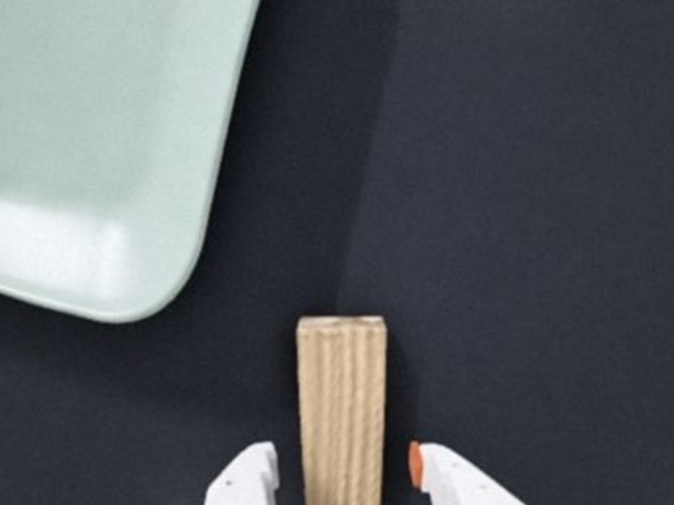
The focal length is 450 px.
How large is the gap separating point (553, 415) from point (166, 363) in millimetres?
115

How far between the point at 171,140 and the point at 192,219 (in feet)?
0.08

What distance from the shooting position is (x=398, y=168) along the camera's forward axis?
110 millimetres

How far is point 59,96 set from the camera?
0.10m

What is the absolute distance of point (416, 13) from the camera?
104 mm

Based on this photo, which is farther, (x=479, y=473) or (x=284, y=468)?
(x=284, y=468)

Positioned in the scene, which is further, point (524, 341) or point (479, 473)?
point (524, 341)

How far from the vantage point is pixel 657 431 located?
119 millimetres

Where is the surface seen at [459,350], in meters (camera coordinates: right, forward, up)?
(0.033, 0.116, -0.026)

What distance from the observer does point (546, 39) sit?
0.10 metres

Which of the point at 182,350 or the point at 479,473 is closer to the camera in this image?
the point at 479,473

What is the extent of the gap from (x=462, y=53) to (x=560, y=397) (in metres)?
0.10

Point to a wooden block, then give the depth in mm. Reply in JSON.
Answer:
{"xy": [347, 473], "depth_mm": 110}

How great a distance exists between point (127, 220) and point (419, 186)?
0.241ft

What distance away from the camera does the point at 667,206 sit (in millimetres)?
109

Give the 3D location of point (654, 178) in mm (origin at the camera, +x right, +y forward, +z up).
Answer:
(93, 108, 24)

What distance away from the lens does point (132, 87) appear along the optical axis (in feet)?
0.34

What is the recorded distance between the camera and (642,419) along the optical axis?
4.67 inches
